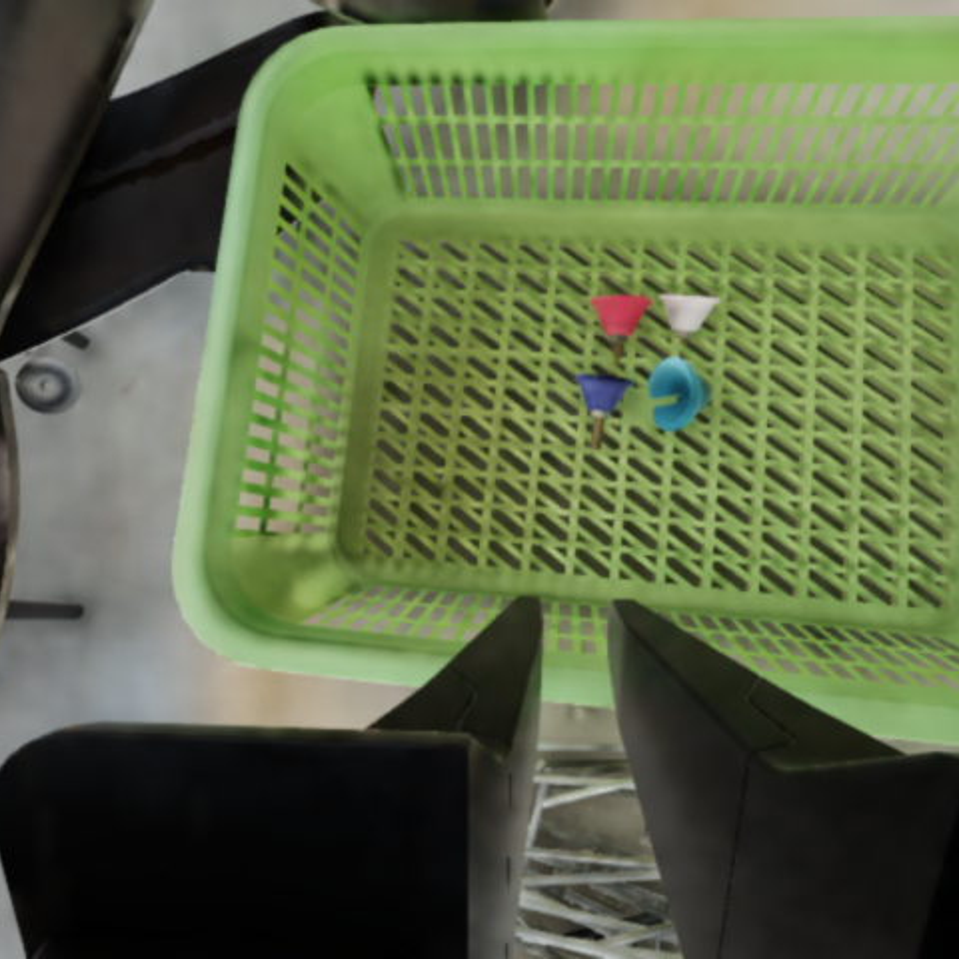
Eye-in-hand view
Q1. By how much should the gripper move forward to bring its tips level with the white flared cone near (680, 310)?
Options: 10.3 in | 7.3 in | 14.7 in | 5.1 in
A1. 5.1 in

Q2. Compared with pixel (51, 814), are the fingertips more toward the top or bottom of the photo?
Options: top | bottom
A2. top

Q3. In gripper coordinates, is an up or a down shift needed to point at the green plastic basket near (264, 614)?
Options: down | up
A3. down

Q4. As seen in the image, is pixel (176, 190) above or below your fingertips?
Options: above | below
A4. above

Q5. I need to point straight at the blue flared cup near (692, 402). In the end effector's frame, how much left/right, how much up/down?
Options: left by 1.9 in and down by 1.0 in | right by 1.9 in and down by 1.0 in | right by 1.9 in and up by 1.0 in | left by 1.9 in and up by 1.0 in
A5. right by 1.9 in and up by 1.0 in

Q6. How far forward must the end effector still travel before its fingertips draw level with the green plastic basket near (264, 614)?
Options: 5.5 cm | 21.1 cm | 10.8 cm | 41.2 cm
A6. 5.5 cm

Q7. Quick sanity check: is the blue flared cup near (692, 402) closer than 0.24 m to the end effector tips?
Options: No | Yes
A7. Yes

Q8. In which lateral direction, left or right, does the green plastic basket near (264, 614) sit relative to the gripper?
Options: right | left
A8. left

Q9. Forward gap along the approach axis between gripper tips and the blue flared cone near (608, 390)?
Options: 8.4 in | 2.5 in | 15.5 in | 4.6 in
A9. 4.6 in

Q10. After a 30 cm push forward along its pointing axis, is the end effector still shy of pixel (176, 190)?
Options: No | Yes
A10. No

